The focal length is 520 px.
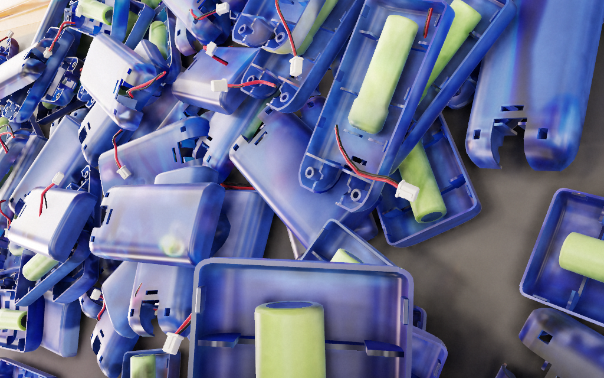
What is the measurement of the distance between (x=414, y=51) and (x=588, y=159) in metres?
0.08

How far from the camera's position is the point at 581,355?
0.17 meters

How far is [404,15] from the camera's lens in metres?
0.23

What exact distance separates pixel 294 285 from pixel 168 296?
0.534ft

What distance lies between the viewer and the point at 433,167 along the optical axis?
24.0 cm

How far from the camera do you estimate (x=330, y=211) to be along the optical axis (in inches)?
9.20

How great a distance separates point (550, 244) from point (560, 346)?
4.2cm

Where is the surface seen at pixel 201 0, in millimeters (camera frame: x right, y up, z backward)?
(-63, 118, -325)

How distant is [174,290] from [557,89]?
19.1 centimetres

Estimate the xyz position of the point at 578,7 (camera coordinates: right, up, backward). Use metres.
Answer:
(0.100, 0.066, -0.188)

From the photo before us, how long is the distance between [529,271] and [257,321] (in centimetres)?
13.0

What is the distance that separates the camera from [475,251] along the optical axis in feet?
0.72

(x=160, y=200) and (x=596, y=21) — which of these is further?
(x=160, y=200)

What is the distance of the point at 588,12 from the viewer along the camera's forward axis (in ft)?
0.61

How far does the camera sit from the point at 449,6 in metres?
0.20

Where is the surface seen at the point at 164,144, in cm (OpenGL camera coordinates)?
(-8.4, 2.7, -31.8)

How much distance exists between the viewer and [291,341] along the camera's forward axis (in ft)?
0.32

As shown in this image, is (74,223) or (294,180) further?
(74,223)

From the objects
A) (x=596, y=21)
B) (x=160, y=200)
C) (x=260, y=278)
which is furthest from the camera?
(x=160, y=200)

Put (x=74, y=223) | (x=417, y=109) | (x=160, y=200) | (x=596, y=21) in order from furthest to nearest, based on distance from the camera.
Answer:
1. (x=74, y=223)
2. (x=160, y=200)
3. (x=417, y=109)
4. (x=596, y=21)

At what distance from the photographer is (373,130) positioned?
0.716 ft

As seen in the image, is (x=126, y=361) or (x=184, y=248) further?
(x=126, y=361)

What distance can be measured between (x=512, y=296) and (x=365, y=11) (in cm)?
13.5
